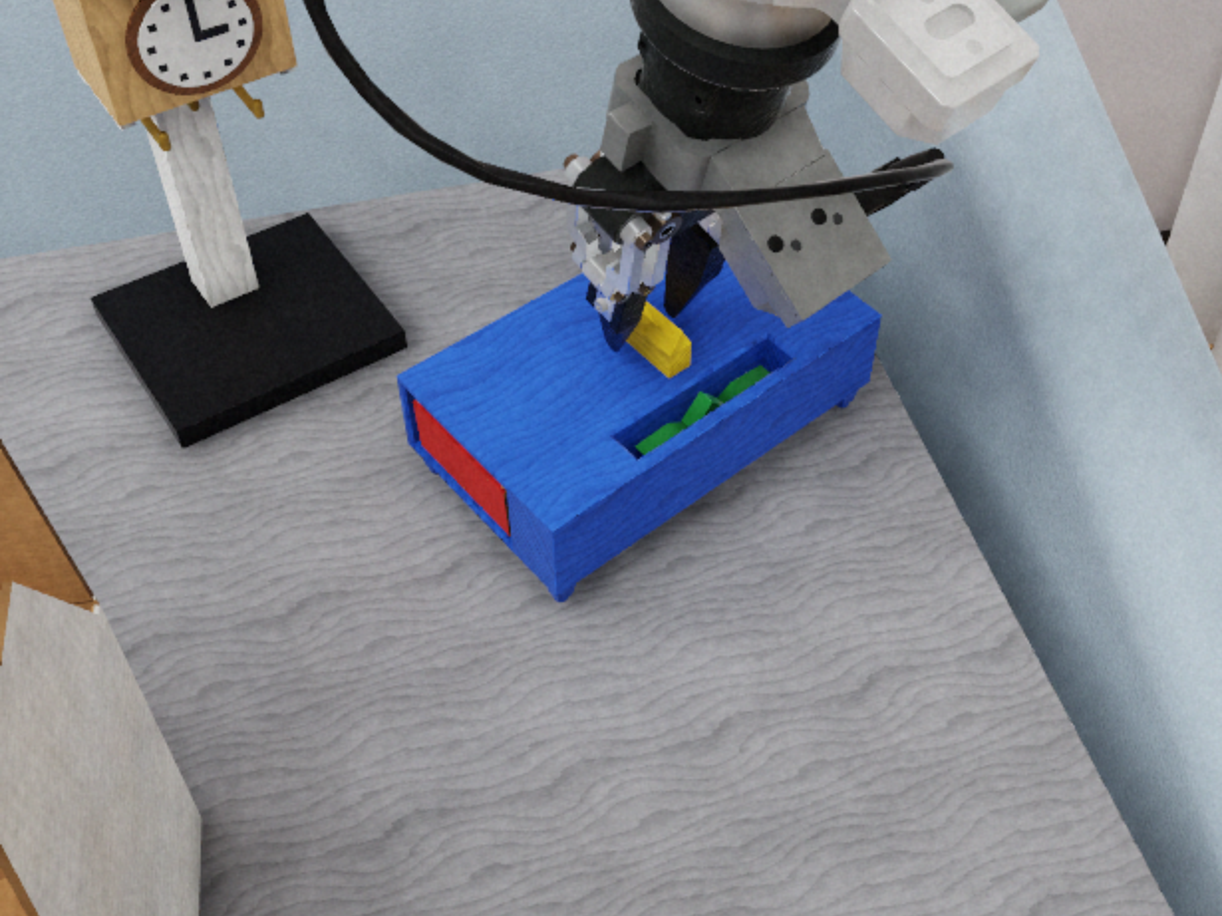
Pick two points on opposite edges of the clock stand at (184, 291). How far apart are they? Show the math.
Actual size ≈ 11.5 cm
Opposite edges: (111, 339), (308, 212)
Apparent size = √((308 - 111)² + (339 - 212)²) = 234 px
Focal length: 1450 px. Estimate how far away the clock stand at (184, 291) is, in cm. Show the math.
Distance from the camera = focal length · actual size / apparent size = 1450 · 11.5 / 234 = 71.3 cm
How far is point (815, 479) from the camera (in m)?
0.655
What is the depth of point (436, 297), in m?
0.716
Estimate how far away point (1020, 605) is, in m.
0.701
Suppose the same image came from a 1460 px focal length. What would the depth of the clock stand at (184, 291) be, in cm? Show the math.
Distance from the camera = focal length · actual size / apparent size = 1460 · 11.5 / 234 = 71.8 cm
